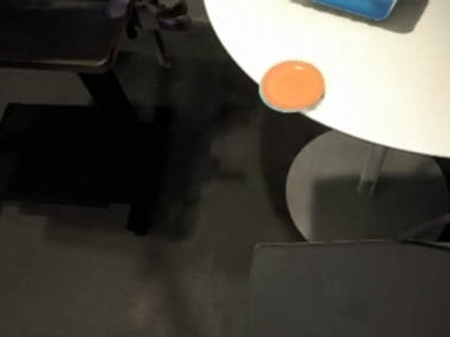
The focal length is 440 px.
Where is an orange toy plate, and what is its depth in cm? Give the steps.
Pixel: (292, 91)
Opposite edges: (261, 84), (324, 84)
Apparent size = 324 - 261 = 63 px
True size ≈ 9.7 cm
Distance = focal length · true size / apparent size = 440 · 9.7 / 63 = 67.7 cm
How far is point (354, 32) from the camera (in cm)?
74.1
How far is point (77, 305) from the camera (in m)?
1.70
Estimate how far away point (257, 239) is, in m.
1.71
